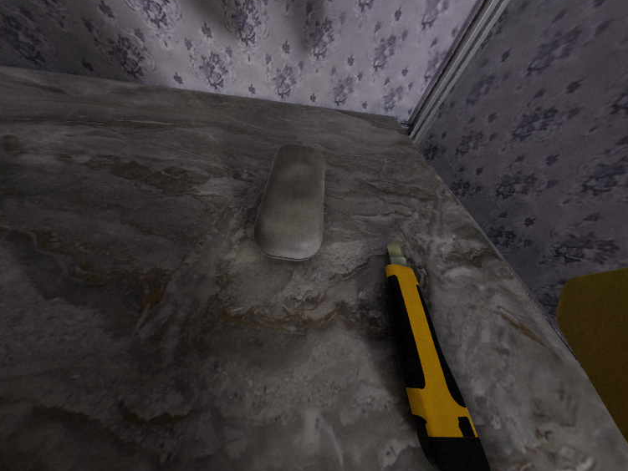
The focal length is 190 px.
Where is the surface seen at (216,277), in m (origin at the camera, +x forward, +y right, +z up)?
(0.162, -0.084, -0.036)

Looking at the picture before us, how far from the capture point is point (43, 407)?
10.6 centimetres

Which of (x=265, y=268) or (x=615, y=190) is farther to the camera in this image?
(x=615, y=190)

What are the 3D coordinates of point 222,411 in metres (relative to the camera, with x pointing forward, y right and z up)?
(0.119, -0.058, -0.111)

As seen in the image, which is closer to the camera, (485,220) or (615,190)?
(615,190)

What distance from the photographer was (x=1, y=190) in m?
0.17

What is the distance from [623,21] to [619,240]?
0.784ft

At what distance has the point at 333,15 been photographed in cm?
28.3

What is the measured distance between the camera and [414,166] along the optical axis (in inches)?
12.82

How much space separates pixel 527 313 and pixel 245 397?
0.946 feet

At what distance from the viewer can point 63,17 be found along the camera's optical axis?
0.24 m

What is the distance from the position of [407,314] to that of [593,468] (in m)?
0.17

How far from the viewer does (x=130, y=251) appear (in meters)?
0.16

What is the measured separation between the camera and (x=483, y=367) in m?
0.16

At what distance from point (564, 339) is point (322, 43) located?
0.56 meters

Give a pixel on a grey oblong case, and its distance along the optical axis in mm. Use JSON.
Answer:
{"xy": [298, 217], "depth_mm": 168}

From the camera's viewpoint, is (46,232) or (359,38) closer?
(46,232)

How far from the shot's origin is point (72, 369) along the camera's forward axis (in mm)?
116
